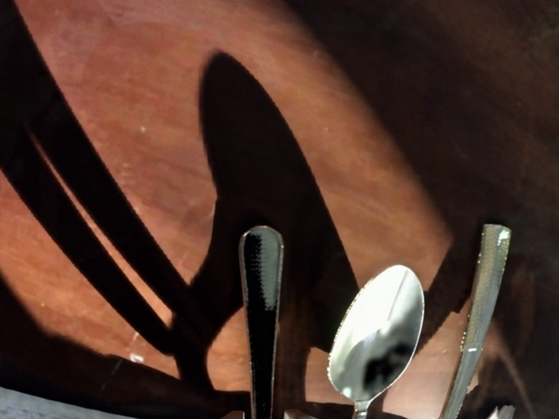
Q1. How long is a straight line from the fingertips to the fork?
A. 0.04 m B. 0.02 m C. 0.09 m
A1. C. 0.09 m

Q2. What distance lies between the spoon at pixel (364, 367) and the tips of the gripper?
A. 0.04 m B. 0.03 m
A2. A. 0.04 m

Q3. left shift needed to align gripper with the point at (446, 147)?
A. No B. Yes
A3. A. No

Q4. What's the depth to the point at (549, 97)?
A. 0.50 m B. 1.01 m C. 0.12 m D. 0.25 m
A4. C. 0.12 m

Q5. Which way is the point at (549, 97), left or right of the gripper jaws?
A. left B. right
A5. B. right

